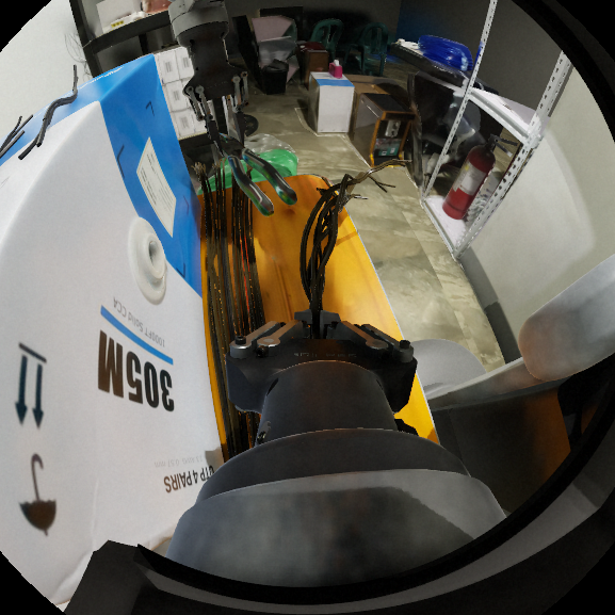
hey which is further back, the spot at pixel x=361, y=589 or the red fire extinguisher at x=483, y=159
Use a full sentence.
Of the two, the spot at pixel x=361, y=589 and the red fire extinguisher at x=483, y=159, the farther is the red fire extinguisher at x=483, y=159.
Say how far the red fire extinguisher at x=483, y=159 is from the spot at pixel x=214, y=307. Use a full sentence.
distance from the red fire extinguisher at x=483, y=159 to the spot at pixel x=214, y=307 is roughly 127 cm
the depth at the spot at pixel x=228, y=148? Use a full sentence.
As far as I can tell, the spot at pixel x=228, y=148 is 34 cm from the camera.
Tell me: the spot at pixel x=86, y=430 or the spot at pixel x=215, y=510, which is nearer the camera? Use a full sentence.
From the camera's viewpoint, the closer of the spot at pixel x=86, y=430 and the spot at pixel x=215, y=510 is the spot at pixel x=215, y=510.
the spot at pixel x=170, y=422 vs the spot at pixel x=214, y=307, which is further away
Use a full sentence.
Between the spot at pixel x=214, y=307 and the spot at pixel x=170, y=422, the one that lies farther from the camera is the spot at pixel x=214, y=307.
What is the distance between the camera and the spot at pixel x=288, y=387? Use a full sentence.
Relative to the camera, the spot at pixel x=288, y=387 sits at a depth of 9 cm.
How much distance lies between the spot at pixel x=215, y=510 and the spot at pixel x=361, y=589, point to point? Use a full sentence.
The direct distance between the spot at pixel x=215, y=510 and the spot at pixel x=361, y=589 works out to 3 cm.
